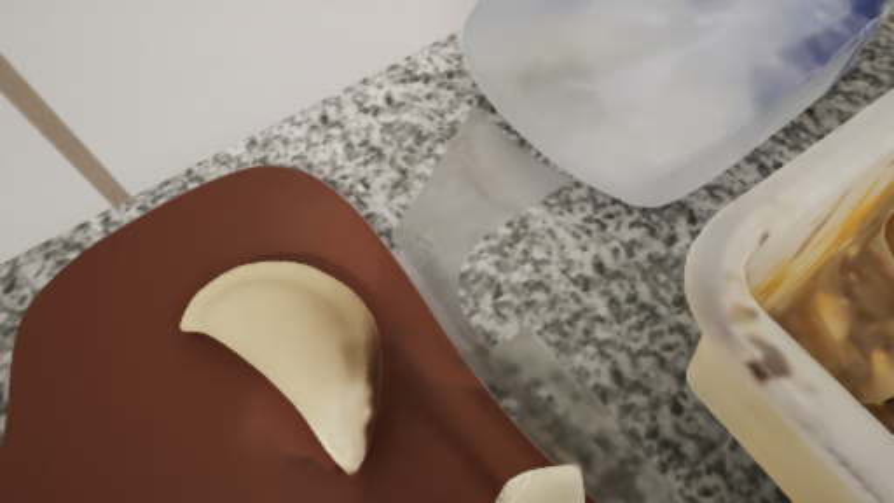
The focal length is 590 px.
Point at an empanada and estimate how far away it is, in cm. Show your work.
Position in the image: (313, 346)
Edge pixels: (275, 384), (354, 293)
Apparent span = sqrt((354 - 275)^2 + (384 - 293)^2) = 121 px
Physical span ≈ 4.5 cm
Depth = focal length * physical span / apparent span = 590 * 4.5 / 121 = 21.9 cm
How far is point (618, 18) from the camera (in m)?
0.287
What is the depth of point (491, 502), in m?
0.206
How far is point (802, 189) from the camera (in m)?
0.169
